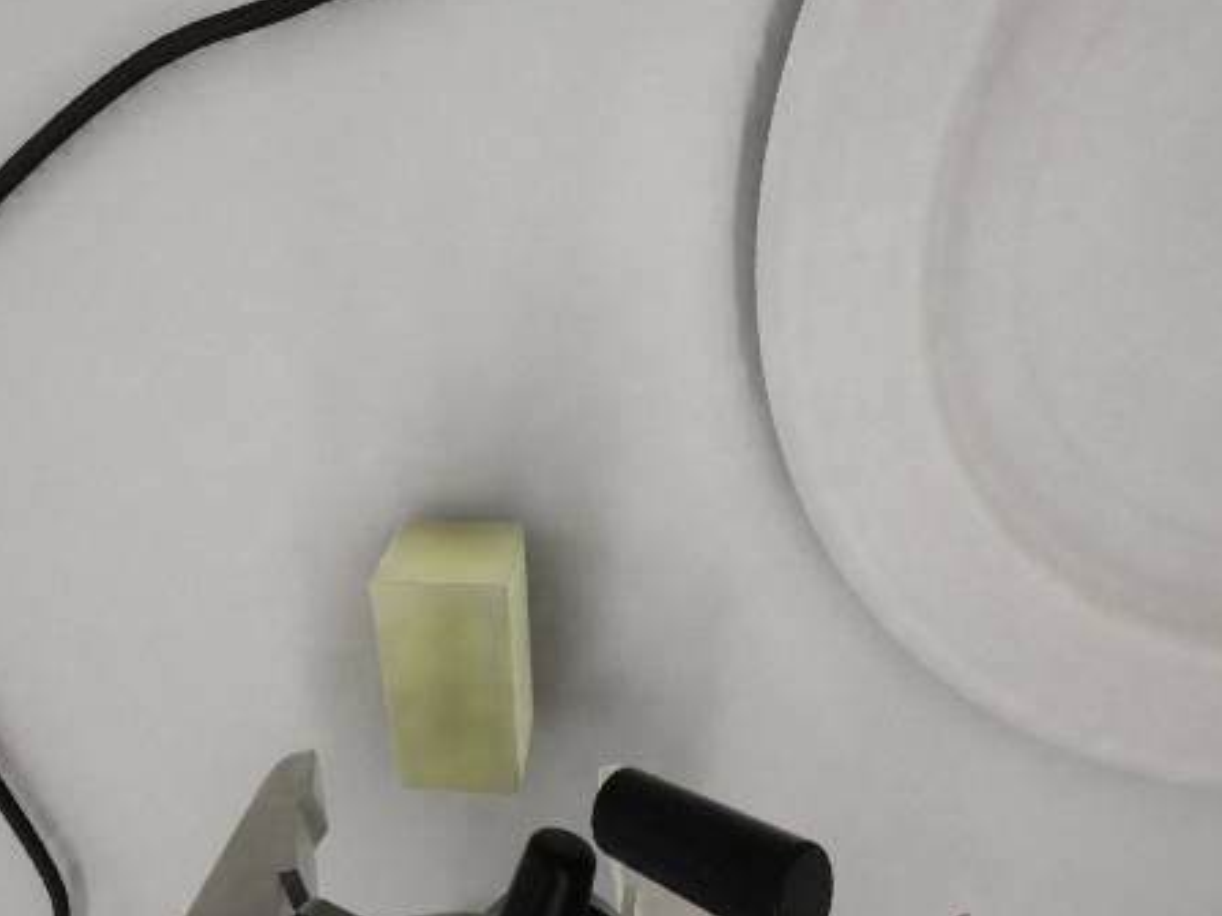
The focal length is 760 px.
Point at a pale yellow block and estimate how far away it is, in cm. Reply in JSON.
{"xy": [477, 646], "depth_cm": 11.2}
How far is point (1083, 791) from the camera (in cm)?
13.4
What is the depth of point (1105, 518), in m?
0.115
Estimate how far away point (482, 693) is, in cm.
11.5
